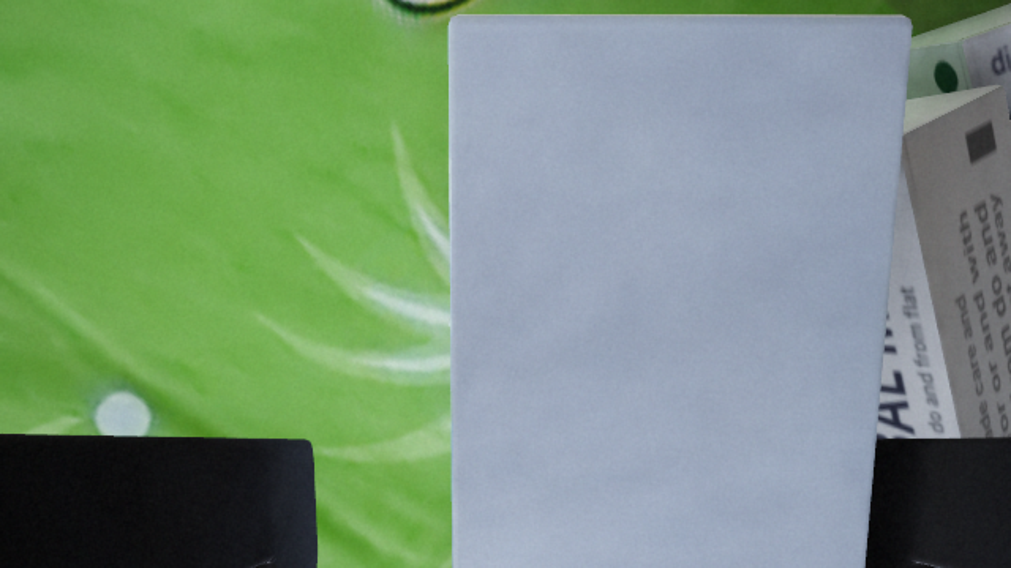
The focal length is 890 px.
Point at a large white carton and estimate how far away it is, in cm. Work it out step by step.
Pixel: (621, 365)
Opposite edges: (450, 291), (889, 291)
Size in pixels = 889 - 450 = 439 px
Real size ~ 3.3 cm
Depth = focal length * real size / size in pixels = 890 * 3.3 / 439 = 6.7 cm
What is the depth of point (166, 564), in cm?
5.2
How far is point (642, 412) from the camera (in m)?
0.07
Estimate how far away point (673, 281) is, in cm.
6.6
